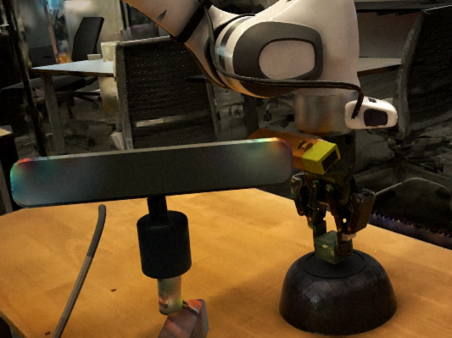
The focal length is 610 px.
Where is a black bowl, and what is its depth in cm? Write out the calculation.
Pixel: (327, 305)
Edge pixels: (280, 295), (394, 290)
Span in the image = sqrt((394 - 280)^2 + (295 - 290)^2) = 114 px
True span: about 15.9 cm
Distance from the camera = focal length * true span / span in the image = 610 * 15.9 / 114 = 85.1 cm
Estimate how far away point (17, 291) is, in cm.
100.4
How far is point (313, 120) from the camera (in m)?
0.75
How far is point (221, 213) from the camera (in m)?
1.25
